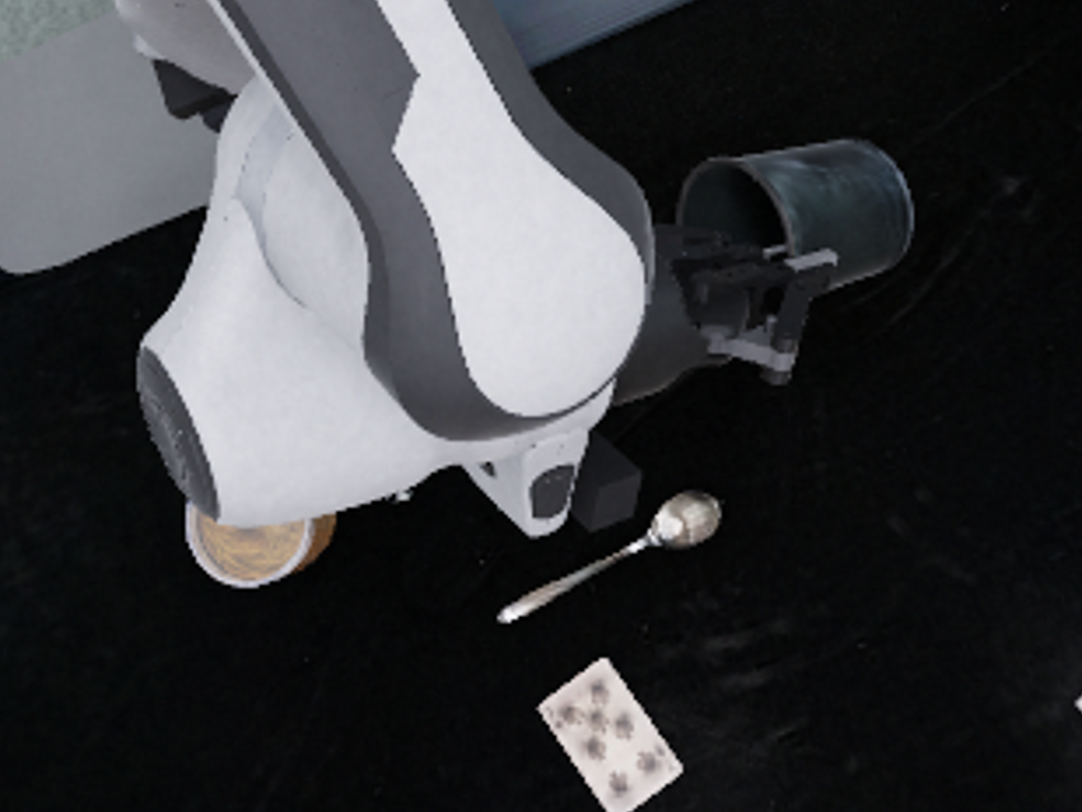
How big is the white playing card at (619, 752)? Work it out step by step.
Actual size ≈ 8.6 cm
Edge pixels: (570, 682), (650, 797)
Apparent size = √((650 - 570)² + (797 - 682)²) = 140 px
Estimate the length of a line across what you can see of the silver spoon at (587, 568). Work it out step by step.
Actual size ≈ 16.1 cm
Edge pixels: (501, 612), (717, 504)
Apparent size = √((717 - 501)² + (612 - 504)²) = 241 px
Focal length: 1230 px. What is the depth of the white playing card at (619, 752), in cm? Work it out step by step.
Distance = focal length · actual size / apparent size = 1230 · 8.6 / 140 = 75.6 cm
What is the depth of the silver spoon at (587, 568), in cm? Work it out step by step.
Distance = focal length · actual size / apparent size = 1230 · 16.1 / 241 = 82.2 cm
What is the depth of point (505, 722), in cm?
81.1
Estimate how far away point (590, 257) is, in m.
0.354
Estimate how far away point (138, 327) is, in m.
0.894
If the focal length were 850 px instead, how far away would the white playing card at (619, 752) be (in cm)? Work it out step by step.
Distance = focal length · actual size / apparent size = 850 · 8.6 / 140 = 52.2 cm
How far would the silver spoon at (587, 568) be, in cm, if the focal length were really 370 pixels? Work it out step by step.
Distance = focal length · actual size / apparent size = 370 · 16.1 / 241 = 24.7 cm
